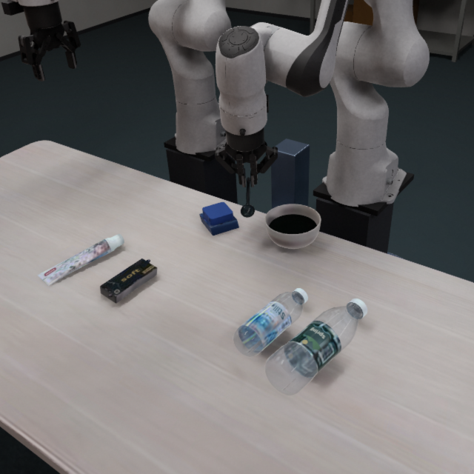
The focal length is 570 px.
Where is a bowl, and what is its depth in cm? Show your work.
Location: (286, 232)
Edge pixels: (265, 226), (319, 226)
Apparent size = 319 - 265 = 54 px
Physical size ≈ 11.3 cm
Depth = focal length * physical size / apparent size = 570 * 11.3 / 54 = 119.3 cm
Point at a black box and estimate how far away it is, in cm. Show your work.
Location: (123, 287)
Edge pixels: (105, 296), (153, 265)
Apparent size = sqrt((153 - 105)^2 + (296 - 265)^2) = 57 px
Physical size ≈ 11.3 cm
Depth = focal length * physical size / apparent size = 570 * 11.3 / 57 = 113.0 cm
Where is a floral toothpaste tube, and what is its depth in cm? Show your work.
Location: (64, 268)
Edge pixels: (42, 280), (108, 245)
Apparent size = sqrt((108 - 42)^2 + (280 - 245)^2) = 75 px
Physical size ≈ 15.2 cm
Depth = focal length * physical size / apparent size = 570 * 15.2 / 75 = 115.5 cm
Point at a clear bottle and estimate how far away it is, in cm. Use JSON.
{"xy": [253, 340], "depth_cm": 93.0}
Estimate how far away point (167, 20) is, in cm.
141.1
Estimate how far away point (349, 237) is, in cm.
136.4
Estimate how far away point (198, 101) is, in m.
1.50
